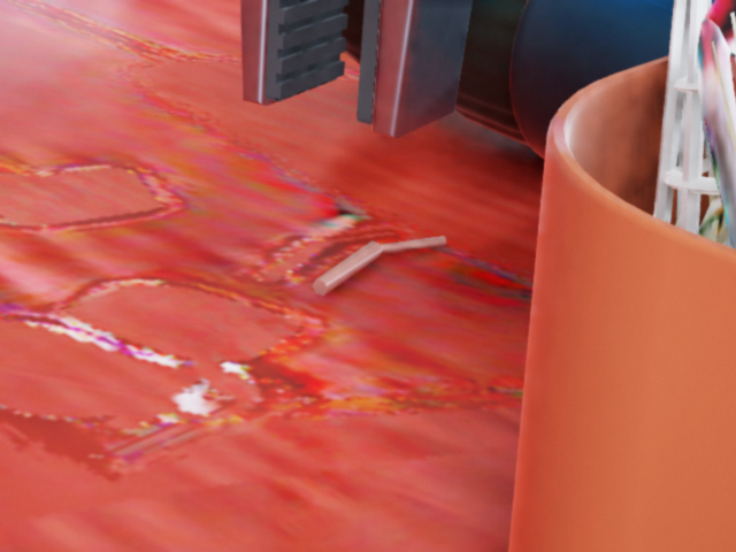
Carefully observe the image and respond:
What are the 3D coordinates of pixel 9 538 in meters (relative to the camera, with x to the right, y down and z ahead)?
(-0.048, 0.035, 0.220)

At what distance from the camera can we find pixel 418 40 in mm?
257

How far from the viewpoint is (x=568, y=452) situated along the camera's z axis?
0.17m

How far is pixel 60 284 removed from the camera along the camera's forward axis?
28.9cm

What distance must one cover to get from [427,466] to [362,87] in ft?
0.21

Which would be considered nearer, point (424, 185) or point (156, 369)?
point (156, 369)

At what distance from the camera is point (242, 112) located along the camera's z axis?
0.37 m

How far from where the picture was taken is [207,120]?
364 millimetres

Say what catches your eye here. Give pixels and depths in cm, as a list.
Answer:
- pale pink bent rod (377,250): 30.0 cm

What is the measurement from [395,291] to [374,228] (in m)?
0.03

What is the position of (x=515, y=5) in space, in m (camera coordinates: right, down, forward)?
(0.029, -0.053, 0.322)

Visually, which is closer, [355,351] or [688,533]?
[688,533]

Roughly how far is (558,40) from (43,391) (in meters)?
0.12

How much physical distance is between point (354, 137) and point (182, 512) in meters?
0.15

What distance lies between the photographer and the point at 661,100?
200mm

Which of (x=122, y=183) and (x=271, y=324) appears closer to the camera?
(x=271, y=324)

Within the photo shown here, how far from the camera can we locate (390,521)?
0.23 m

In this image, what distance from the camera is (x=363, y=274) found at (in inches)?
11.69
